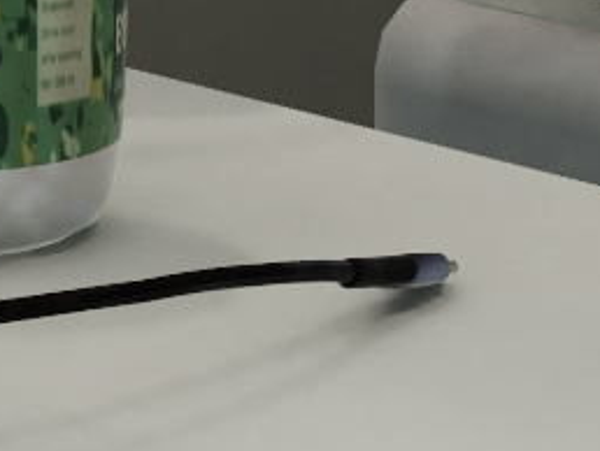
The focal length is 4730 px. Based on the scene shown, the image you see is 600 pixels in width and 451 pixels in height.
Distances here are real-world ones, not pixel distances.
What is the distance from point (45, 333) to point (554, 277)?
11.0 cm

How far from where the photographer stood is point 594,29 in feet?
4.046

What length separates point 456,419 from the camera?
2.835 feet

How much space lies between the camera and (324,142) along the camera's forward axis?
1085 mm

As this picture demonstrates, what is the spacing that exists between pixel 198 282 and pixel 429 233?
0.139 m

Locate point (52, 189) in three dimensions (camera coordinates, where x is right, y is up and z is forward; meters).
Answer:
(-0.051, 0.007, 0.978)

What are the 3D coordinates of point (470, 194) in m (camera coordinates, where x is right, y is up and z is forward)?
(0.037, 0.007, 1.035)

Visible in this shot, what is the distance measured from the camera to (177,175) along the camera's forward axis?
41.51 inches

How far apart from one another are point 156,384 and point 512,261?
0.116m

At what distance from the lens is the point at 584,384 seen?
886 mm

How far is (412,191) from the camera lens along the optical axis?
1.038 m

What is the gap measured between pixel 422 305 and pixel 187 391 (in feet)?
0.251

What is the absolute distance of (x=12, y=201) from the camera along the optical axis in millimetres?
974

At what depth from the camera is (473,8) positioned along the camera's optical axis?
126.5 cm

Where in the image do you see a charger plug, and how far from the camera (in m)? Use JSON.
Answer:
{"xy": [382, 273], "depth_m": 0.927}
